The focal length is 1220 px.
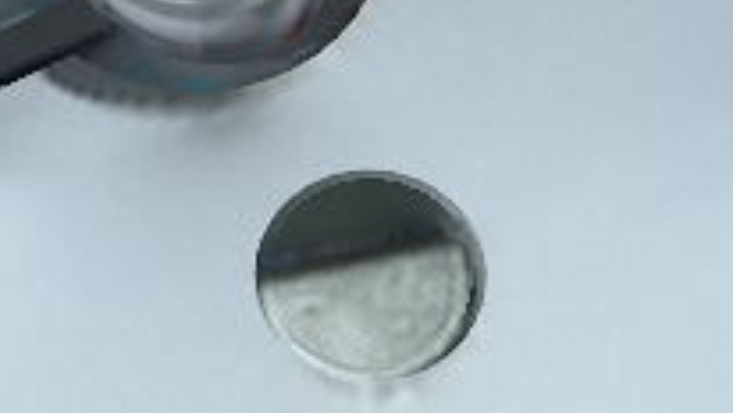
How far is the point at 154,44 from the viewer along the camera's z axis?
0.17 metres

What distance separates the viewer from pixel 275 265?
141mm

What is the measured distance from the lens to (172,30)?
16.0cm

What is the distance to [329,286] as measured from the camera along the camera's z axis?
0.14m

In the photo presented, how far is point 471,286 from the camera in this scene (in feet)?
0.46

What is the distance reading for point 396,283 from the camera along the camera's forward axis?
0.458 feet

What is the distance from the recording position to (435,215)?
14.4 cm

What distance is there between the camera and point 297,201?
0.14 metres

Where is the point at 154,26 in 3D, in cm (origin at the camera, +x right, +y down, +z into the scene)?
(-2.7, -2.3, 16.0)
